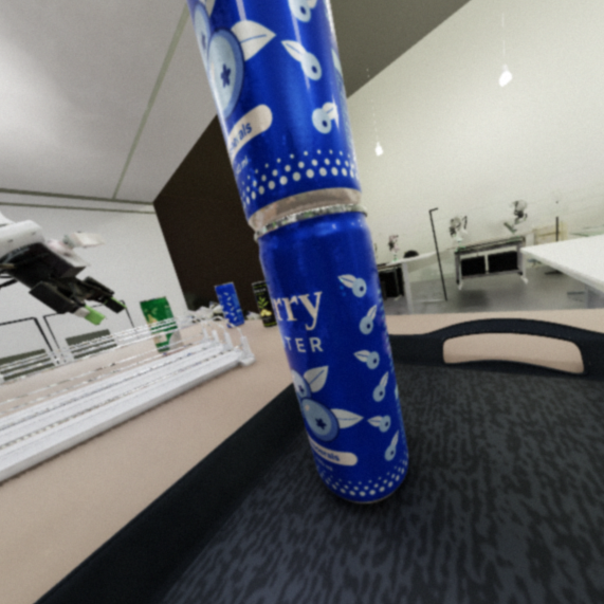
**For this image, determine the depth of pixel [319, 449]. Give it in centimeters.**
9.4 cm

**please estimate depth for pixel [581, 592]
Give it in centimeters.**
5.2 cm

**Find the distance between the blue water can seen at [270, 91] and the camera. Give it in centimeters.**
6.8 cm

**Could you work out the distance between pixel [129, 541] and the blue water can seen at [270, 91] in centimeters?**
17.9 cm

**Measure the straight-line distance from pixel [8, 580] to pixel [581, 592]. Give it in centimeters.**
24.5 cm

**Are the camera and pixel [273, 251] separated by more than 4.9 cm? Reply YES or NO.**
YES

